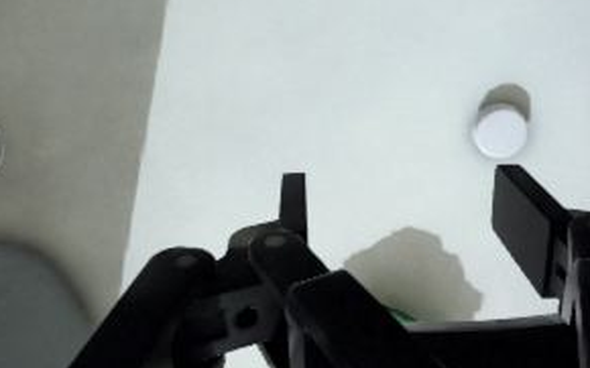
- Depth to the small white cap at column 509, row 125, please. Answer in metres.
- 0.30m
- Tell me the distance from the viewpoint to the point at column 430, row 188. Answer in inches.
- 13in
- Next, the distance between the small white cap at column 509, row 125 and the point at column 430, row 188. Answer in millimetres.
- 59mm
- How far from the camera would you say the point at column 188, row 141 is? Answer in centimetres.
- 32cm
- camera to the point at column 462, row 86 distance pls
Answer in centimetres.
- 30cm
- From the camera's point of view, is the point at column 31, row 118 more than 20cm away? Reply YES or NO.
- YES
